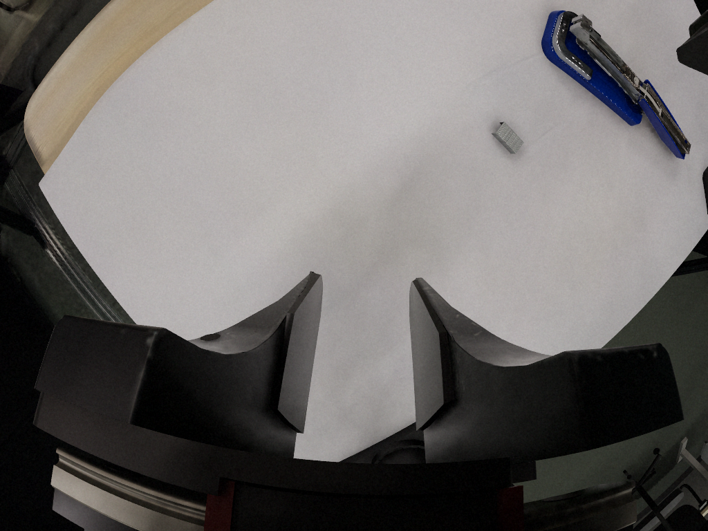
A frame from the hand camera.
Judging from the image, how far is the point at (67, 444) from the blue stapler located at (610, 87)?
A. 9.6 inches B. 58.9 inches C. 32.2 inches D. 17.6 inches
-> B. 58.9 inches
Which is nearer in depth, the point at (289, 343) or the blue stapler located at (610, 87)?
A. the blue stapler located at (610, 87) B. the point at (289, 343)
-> B. the point at (289, 343)
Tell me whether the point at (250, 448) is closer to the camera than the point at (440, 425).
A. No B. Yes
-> B. Yes
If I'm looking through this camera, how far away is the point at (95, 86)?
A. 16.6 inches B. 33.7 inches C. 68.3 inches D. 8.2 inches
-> D. 8.2 inches
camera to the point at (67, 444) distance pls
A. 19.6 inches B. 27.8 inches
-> B. 27.8 inches
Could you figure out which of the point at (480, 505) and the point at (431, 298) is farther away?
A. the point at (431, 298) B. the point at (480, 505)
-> A. the point at (431, 298)
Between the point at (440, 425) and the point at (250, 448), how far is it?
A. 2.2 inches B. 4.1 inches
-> A. 2.2 inches
